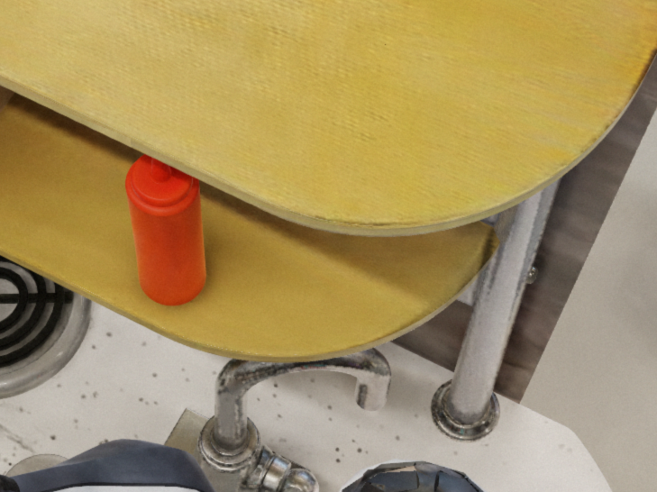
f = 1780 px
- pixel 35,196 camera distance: 923 millimetres
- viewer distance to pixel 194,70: 755 millimetres
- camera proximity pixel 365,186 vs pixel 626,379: pixel 365,186
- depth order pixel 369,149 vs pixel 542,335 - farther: pixel 542,335
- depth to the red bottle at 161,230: 836 millimetres
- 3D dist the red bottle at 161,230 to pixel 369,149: 138 millimetres
